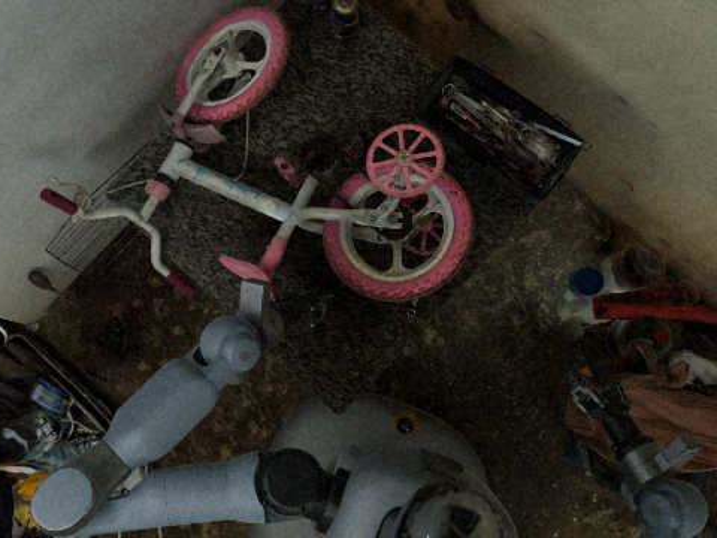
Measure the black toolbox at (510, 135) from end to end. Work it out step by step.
Physical size ≈ 31.9 cm
Endpoints: (432, 80), (565, 174)
Size in pixels = √((565 − 432)² + (174 − 80)²) = 163 px
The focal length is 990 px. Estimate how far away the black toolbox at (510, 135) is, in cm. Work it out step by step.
Distance = focal length × physical size ÷ size in pixels = 990 × 31.9 ÷ 163 = 193.7 cm
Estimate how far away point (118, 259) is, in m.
2.845
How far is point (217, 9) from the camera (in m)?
2.128
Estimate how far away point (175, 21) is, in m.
1.997
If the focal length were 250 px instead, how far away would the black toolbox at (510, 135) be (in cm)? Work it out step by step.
Distance = focal length × physical size ÷ size in pixels = 250 × 31.9 ÷ 163 = 48.9 cm
